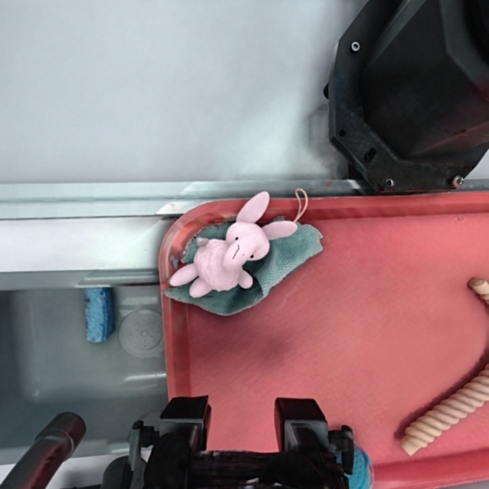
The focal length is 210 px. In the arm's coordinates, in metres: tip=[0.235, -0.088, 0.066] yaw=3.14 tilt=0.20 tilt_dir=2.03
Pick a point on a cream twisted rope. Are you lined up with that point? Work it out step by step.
Cream twisted rope: at (446, 409)
Going straight down, the gripper lands at: (239, 364)
Gap right in the image ≈ 0.212 m
Gap up in the image ≈ -0.054 m
Image right, in the arm's axes = (cos(yaw), sin(yaw)) = (cos(3.14), sin(3.14)) = (-1.000, 0.002)
Image up, in the arm's axes = (-sin(yaw), cos(yaw)) = (-0.002, -1.000)
Move = gap right * image right + gap up * image up = 0.212 * (-1.000, 0.002) + (-0.054) * (-0.002, -1.000) = (-0.212, 0.054) m
Target = tip + move = (0.235, -0.088) + (-0.212, 0.054) = (0.023, -0.034) m
Distance to move = sqrt((-0.212)^2 + 0.054^2) = 0.219 m
Lined up (within 0.02 m)? 0.219 >= 0.02, so no
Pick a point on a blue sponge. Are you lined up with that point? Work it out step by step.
Blue sponge: at (104, 311)
Going straight down, the gripper lands at: (239, 364)
Gap right in the image ≈ -0.148 m
Gap up in the image ≈ 0.041 m
Image right, in the arm's axes = (cos(yaw), sin(yaw)) = (cos(3.14), sin(3.14)) = (-1.000, 0.002)
Image up, in the arm's axes = (-sin(yaw), cos(yaw)) = (-0.002, -1.000)
Move = gap right * image right + gap up * image up = -0.148 * (-1.000, 0.002) + 0.041 * (-0.002, -1.000) = (0.148, -0.041) m
Target = tip + move = (0.235, -0.088) + (0.148, -0.041) = (0.383, -0.129) m
Distance to move = sqrt(0.148^2 + (-0.041)^2) = 0.154 m
Lined up (within 0.02 m)? 0.154 >= 0.02, so no
